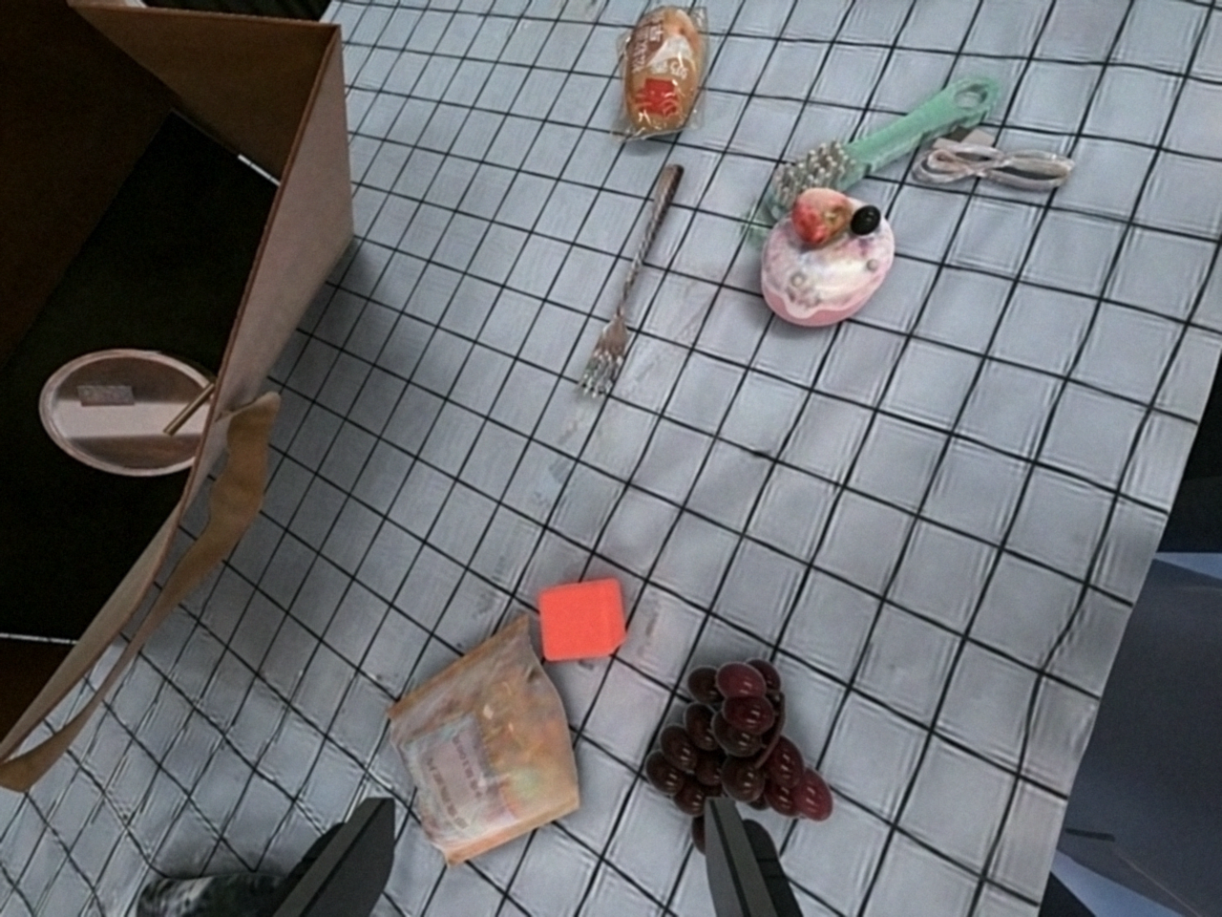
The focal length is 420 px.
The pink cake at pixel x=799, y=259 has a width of 65 mm.
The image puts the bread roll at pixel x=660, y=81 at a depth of 274 mm.
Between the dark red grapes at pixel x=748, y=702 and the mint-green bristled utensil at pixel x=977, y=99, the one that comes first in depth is the dark red grapes.
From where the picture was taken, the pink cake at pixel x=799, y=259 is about 228 mm away.
